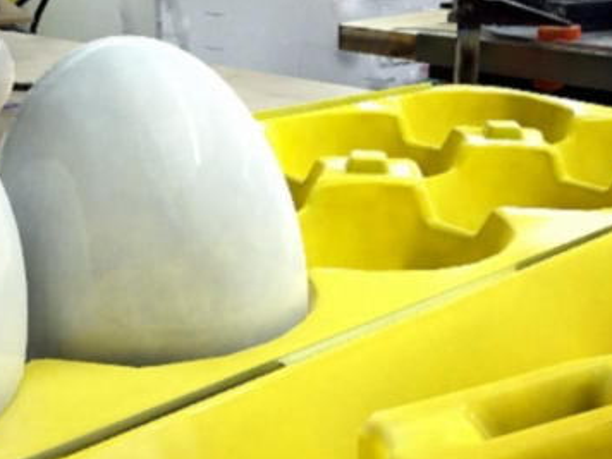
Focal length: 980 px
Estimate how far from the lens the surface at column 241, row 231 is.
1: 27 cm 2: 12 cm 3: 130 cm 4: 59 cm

2: 12 cm

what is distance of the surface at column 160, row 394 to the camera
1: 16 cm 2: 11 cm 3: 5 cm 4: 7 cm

2: 11 cm

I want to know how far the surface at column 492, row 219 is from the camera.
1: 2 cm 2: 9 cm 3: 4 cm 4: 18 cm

4: 18 cm

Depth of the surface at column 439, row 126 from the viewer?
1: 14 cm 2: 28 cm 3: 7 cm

2: 28 cm

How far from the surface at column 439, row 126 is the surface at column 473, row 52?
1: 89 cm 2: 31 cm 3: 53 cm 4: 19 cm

3: 53 cm

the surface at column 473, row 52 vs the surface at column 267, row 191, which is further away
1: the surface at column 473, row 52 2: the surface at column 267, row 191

1: the surface at column 473, row 52

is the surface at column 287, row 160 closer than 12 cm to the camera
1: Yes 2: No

2: No

